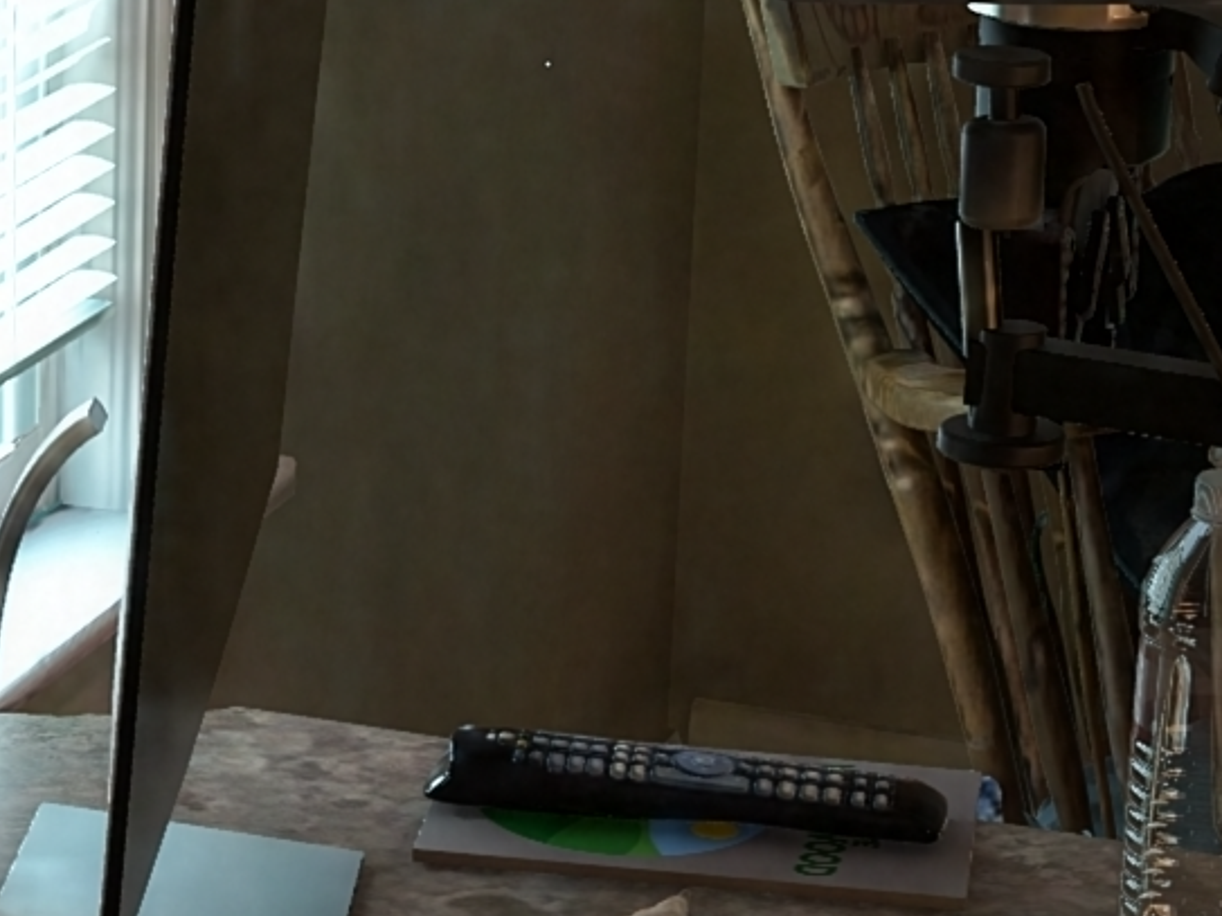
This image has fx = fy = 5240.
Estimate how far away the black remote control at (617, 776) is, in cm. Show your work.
Actual size ≈ 21.3 cm
Edges: (439, 762), (947, 804)
Apparent size = √((947 - 439)² + (804 - 762)²) = 510 px
Depth = focal length × actual size / apparent size = 5240 × 21.3 / 510 = 218.8 cm
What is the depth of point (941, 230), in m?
2.615
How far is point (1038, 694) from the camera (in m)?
2.572
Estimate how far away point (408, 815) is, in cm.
221.6
